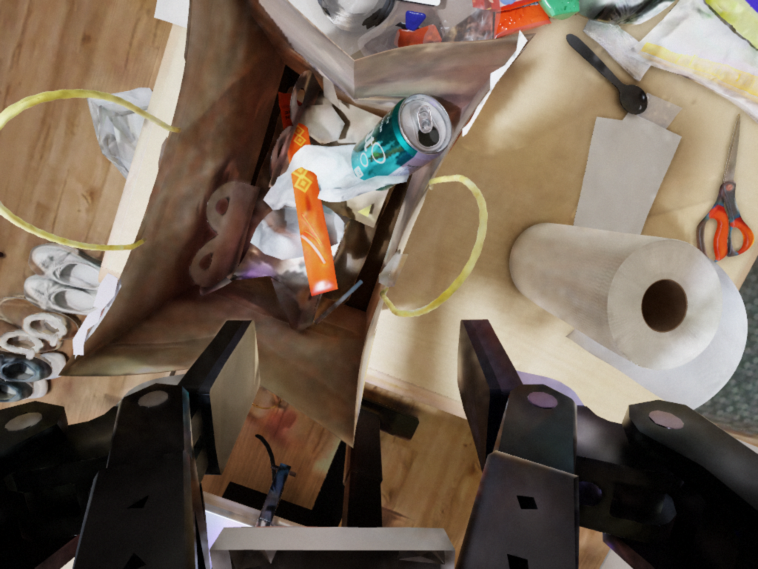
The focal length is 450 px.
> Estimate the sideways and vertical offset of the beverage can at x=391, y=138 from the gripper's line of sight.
right 0.6 in, up 2.0 in
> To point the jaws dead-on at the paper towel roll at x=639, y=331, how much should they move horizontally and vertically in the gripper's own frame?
right 9.2 in, down 4.3 in
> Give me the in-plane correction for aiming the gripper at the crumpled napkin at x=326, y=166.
left 1.9 in, up 0.8 in
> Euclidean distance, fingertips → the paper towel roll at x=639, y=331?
13.9 in
